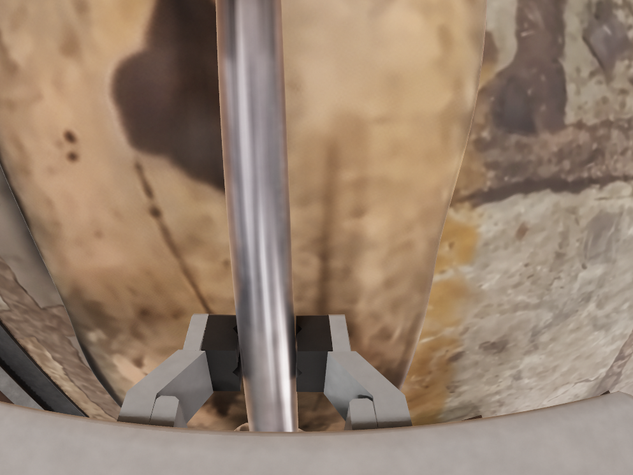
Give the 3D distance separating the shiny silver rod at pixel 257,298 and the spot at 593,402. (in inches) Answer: Best guess: 3.4 in.
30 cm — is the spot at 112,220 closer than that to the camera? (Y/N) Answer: Y.
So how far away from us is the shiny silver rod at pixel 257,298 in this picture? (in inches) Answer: Close to 3.6 in.
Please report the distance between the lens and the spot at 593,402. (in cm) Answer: About 7.7 cm from the camera.
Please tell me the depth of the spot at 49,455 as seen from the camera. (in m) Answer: 0.059 m or so.
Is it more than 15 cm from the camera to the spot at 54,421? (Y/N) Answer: N.
